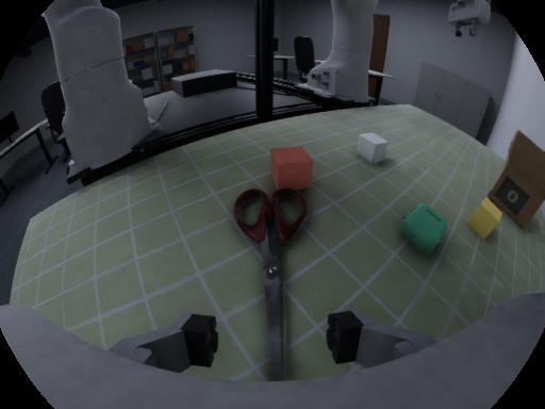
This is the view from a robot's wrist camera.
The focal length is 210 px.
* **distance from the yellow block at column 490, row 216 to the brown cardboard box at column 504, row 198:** 14.3 centimetres
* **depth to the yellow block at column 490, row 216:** 14.3 centimetres
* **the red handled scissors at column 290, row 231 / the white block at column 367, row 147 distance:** 17.9 centimetres
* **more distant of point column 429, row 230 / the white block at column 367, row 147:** the white block at column 367, row 147
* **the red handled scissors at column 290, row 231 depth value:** 16.1 centimetres
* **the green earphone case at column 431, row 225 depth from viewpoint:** 15.0 centimetres
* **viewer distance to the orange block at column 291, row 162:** 18.9 centimetres
